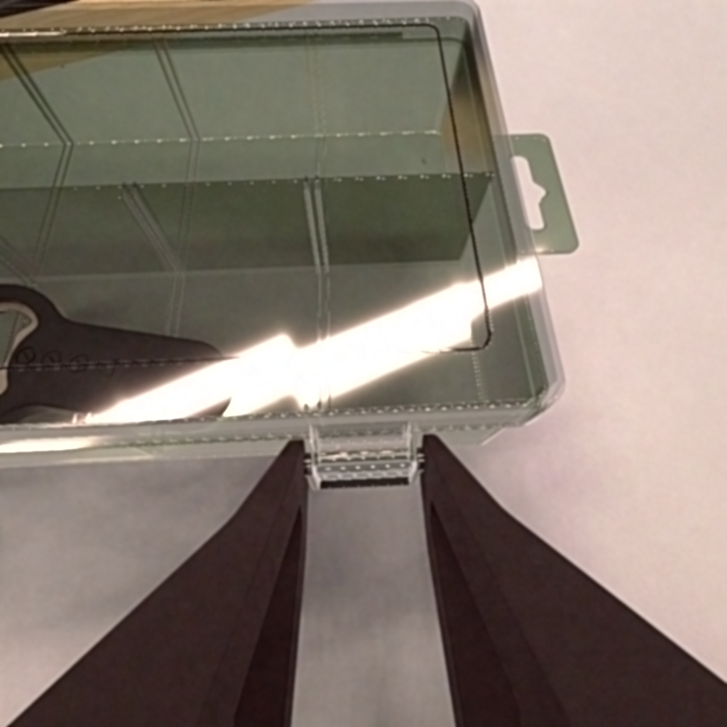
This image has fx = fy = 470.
(1) farther from camera: the point at <181, 648> than the point at <277, 689>?
Solution: no
(2) farther from camera: the point at <258, 567> than the point at <20, 3>?
Solution: no
(3) farther from camera: the point at <449, 572> than the point at <468, 564>?
Solution: yes
(4) Compute the depth of the point at <459, 583> in camera coordinates.
Solution: 9.2 centimetres
(5) Using depth, how far is the point at <181, 648> from the point at <468, 564>?
Solution: 4.1 centimetres
